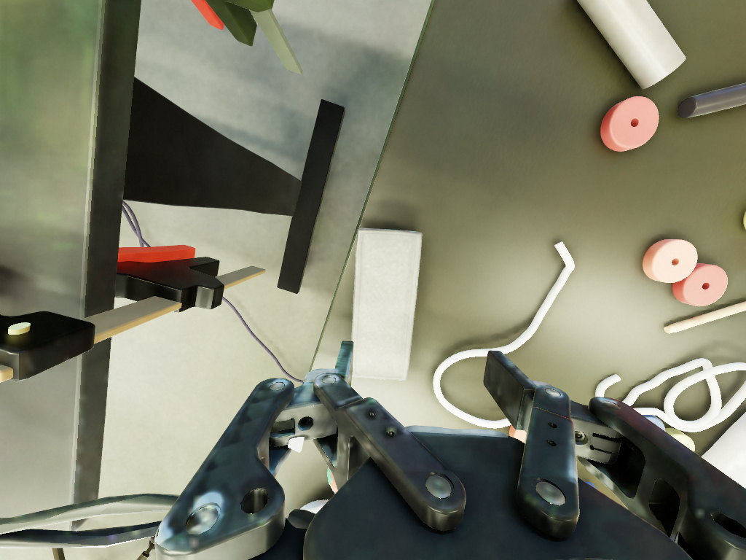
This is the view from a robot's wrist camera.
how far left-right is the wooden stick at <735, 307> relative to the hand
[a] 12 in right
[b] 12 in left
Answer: a
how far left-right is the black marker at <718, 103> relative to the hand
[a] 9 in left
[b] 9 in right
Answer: b
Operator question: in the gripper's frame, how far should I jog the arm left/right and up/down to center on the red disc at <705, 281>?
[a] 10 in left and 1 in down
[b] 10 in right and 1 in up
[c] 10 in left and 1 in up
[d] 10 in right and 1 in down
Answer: b
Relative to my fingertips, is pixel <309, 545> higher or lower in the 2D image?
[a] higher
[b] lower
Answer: b
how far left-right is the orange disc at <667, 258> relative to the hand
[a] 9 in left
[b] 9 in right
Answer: b
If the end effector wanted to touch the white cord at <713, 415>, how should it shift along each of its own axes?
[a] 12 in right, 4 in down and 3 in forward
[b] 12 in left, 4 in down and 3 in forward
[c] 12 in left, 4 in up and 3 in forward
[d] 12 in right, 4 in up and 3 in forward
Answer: a
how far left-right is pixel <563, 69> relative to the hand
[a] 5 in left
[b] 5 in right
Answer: b
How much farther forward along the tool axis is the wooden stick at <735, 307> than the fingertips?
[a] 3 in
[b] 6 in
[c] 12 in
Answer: a
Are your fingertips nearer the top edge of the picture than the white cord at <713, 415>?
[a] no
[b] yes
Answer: b
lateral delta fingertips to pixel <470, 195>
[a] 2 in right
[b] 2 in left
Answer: a
